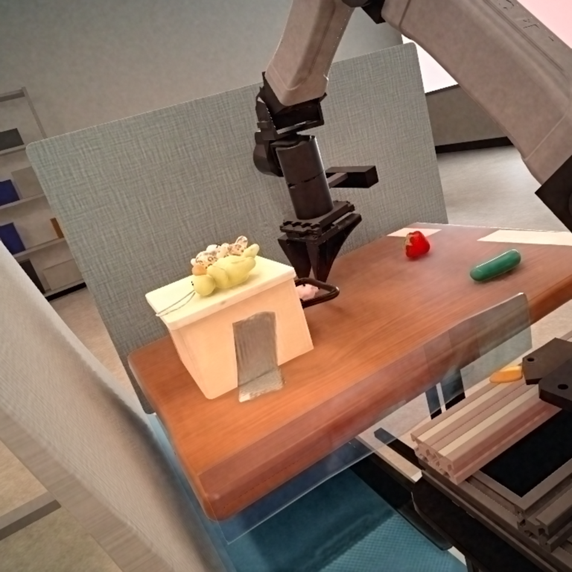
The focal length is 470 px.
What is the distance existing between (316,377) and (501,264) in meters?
0.274

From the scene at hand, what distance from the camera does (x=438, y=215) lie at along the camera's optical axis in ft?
3.135

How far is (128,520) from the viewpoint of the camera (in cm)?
27.4

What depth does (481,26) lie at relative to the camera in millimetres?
325

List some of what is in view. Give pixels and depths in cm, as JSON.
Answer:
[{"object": "drawer handle", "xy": [333, 290], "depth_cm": 56.7}, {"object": "toy fruit", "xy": [418, 245], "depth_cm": 71.0}, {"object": "green cucumber", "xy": [511, 255], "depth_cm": 57.9}, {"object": "yellow plush toy", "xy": [223, 275], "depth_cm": 49.4}]

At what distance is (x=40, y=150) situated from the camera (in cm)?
62.1

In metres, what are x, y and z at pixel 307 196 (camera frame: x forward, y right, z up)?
(0.651, 0.030, 0.124)

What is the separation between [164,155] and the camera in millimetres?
694

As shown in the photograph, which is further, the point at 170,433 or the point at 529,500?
the point at 170,433

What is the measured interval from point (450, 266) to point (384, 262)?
11.8cm

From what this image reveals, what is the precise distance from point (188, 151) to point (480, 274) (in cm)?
44.8

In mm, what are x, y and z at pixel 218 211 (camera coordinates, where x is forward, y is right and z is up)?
(745, -107, 117)

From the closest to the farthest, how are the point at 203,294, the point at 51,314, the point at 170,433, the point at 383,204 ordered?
the point at 170,433, the point at 203,294, the point at 51,314, the point at 383,204

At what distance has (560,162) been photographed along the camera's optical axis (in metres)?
0.306

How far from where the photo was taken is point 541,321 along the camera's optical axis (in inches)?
66.77

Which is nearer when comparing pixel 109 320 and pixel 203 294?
pixel 203 294

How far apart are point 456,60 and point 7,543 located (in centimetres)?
171.2

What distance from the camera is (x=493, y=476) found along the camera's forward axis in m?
0.313
